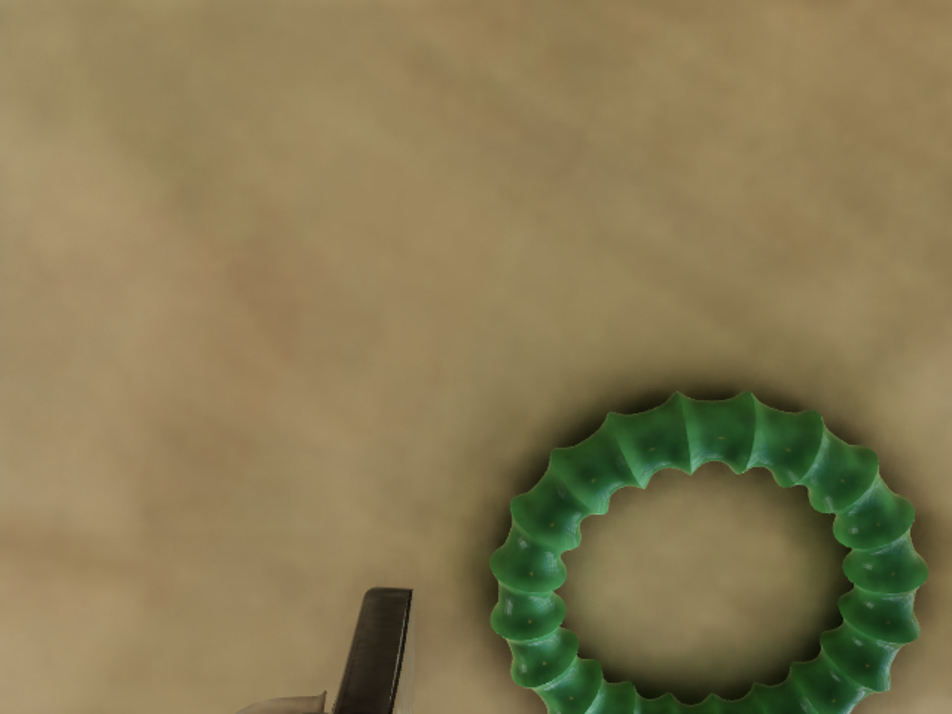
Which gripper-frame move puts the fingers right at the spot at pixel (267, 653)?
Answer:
6.8 centimeters left / 0.9 centimeters down / 0.6 centimeters forward
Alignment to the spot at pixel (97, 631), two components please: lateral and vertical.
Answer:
9.5 centimeters left / 0.5 centimeters down
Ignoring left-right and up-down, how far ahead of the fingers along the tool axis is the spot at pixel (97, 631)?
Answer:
0.6 centimeters
